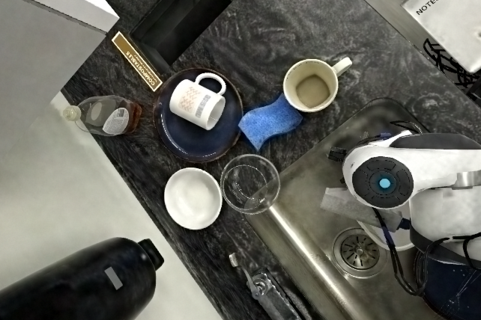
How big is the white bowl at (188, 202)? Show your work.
Actual size ~ 13.9 cm
Endpoints: (193, 167), (193, 229)
Size in pixels = 229 - 167 = 62 px
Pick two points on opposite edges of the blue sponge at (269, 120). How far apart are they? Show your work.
Actual size ~ 6.8 cm
Endpoints: (261, 106), (278, 135)
Size in pixels = sqrt((278 - 261)**2 + (135 - 106)**2) = 34 px
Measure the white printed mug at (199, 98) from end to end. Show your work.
Actual size ~ 11.8 cm
Endpoints: (188, 120), (212, 73)
Size in pixels = sqrt((212 - 188)**2 + (120 - 73)**2) = 53 px
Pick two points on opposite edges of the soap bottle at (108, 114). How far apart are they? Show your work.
Actual size ~ 9.4 cm
Endpoints: (105, 136), (111, 95)
Size in pixels = sqrt((111 - 105)**2 + (136 - 95)**2) = 41 px
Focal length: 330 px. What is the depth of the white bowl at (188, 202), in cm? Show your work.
Distance = focal length * actual size / size in pixels = 330 * 13.9 / 62 = 74.0 cm
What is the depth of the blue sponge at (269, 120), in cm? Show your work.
Distance = focal length * actual size / size in pixels = 330 * 6.8 / 34 = 66.0 cm
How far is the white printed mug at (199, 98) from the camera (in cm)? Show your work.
Distance = focal length * actual size / size in pixels = 330 * 11.8 / 53 = 73.5 cm
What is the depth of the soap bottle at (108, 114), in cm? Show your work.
Distance = focal length * actual size / size in pixels = 330 * 9.4 / 41 = 75.7 cm
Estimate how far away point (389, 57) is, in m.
0.631
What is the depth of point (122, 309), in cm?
36.8
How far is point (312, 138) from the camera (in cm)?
68.5
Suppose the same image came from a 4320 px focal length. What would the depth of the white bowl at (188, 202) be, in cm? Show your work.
Distance = focal length * actual size / size in pixels = 4320 * 13.9 / 62 = 968.5 cm
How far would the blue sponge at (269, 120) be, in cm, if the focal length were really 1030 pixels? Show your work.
Distance = focal length * actual size / size in pixels = 1030 * 6.8 / 34 = 206.0 cm
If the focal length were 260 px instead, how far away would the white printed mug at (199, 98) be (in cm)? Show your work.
Distance = focal length * actual size / size in pixels = 260 * 11.8 / 53 = 57.9 cm
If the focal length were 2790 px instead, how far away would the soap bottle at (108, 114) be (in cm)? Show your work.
Distance = focal length * actual size / size in pixels = 2790 * 9.4 / 41 = 639.7 cm
